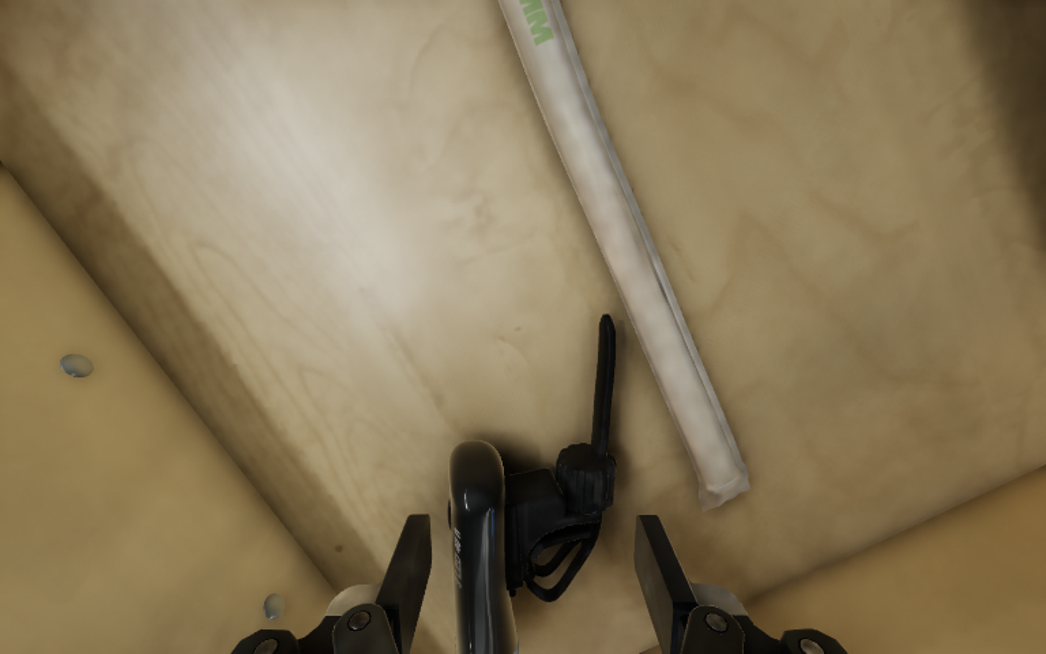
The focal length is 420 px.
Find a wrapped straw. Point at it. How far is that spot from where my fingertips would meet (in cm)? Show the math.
Where the fingertips would meet: at (532, 522), depth ~ 15.2 cm
Wrapped straw: at (677, 352), depth ~ 14.1 cm
Ahead = object depth - fingertip depth = 14.1 - 15.2 = -1.1 cm
Right of the fingertips ~ 4.9 cm
Down from the fingertips ~ -6.3 cm
Distance = sqrt(ahead**2 + right**2 + down**2) = sqrt((-1.1)**2 + 4.9**2 + (-6.3)**2) = 8.1 cm
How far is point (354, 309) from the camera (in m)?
0.151
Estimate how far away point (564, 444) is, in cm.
16.1
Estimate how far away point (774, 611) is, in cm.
16.7
